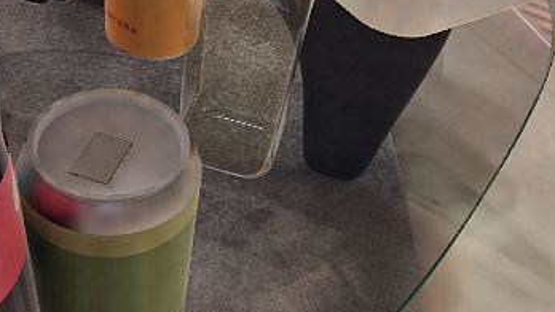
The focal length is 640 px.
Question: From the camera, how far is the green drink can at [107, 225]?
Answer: 8.1 inches

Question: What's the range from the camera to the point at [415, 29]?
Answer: 20.0 inches

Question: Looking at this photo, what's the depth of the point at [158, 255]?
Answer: 8.9 inches

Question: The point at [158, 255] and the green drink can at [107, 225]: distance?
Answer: 1.1 inches

